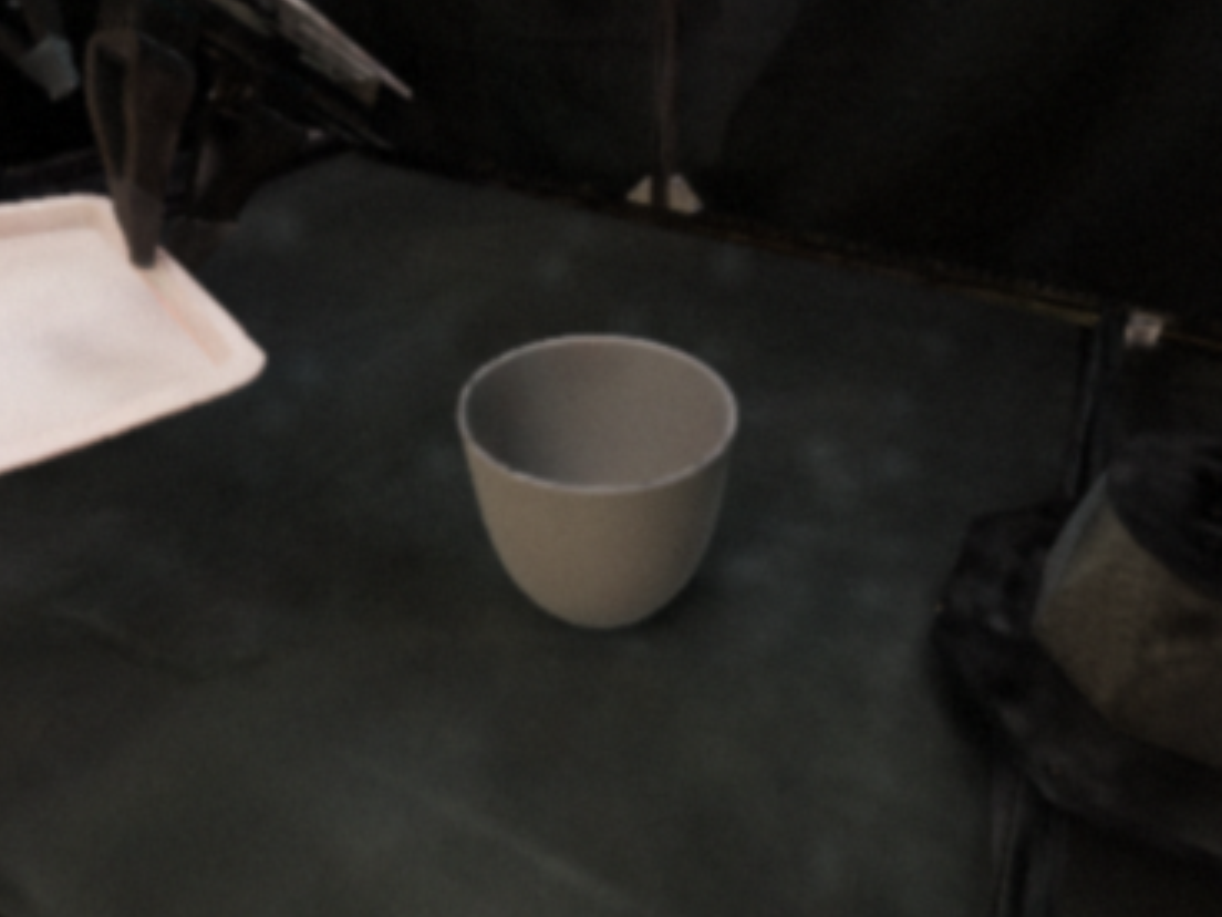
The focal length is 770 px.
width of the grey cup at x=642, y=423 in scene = 10.7 centimetres
